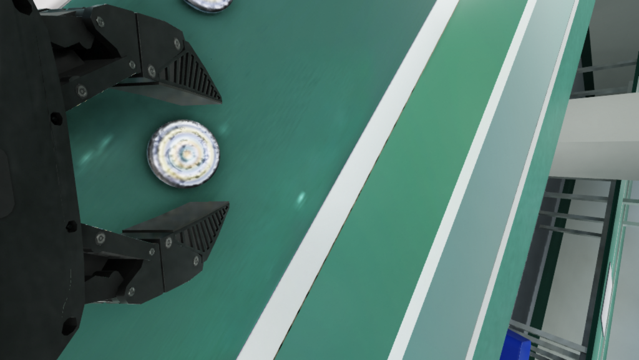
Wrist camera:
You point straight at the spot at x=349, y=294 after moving 9.8 centimetres right and 16.1 centimetres down.
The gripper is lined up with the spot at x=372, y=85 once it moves 12.3 centimetres right and 7.1 centimetres up.
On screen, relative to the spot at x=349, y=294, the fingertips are higher.
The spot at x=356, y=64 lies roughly 19.4 centimetres from the fingertips.
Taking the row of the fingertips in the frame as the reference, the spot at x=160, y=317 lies below it.
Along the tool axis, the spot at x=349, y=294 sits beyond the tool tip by 12.0 centimetres.
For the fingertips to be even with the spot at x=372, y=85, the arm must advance 15.6 centimetres.
